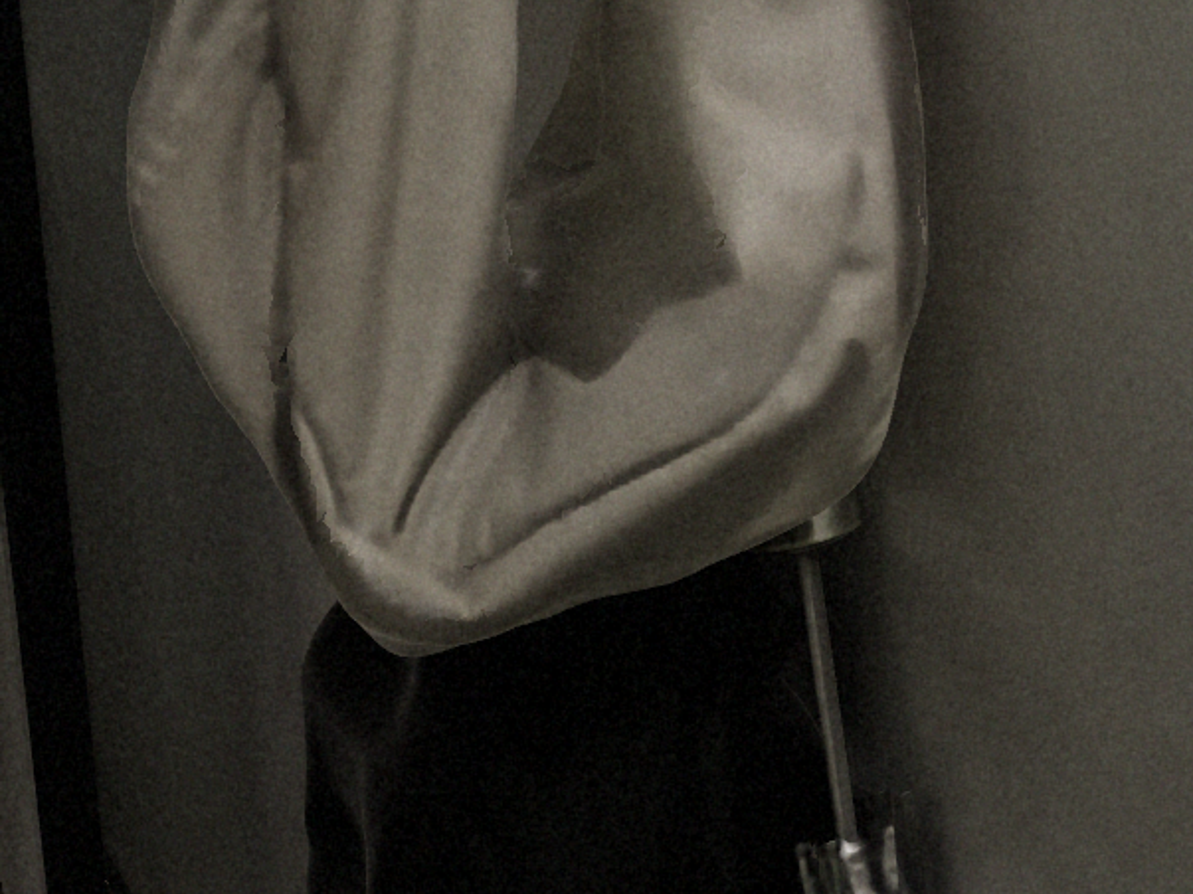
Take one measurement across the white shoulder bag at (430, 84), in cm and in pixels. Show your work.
Physical size ≈ 20.0 cm
Opposite edges: (137, 84), (919, 84)
Size in the image = 919 - 137 = 782 px
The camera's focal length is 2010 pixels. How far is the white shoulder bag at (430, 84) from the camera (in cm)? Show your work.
Depth = focal length × physical size / size in the image = 2010 × 20.0 / 782 = 51.4 cm
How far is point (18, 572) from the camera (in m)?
1.030
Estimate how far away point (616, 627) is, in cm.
60.2
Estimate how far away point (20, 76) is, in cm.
96.0
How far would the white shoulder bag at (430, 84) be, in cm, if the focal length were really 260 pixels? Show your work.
Depth = focal length × physical size / size in the image = 260 × 20.0 / 782 = 6.6 cm
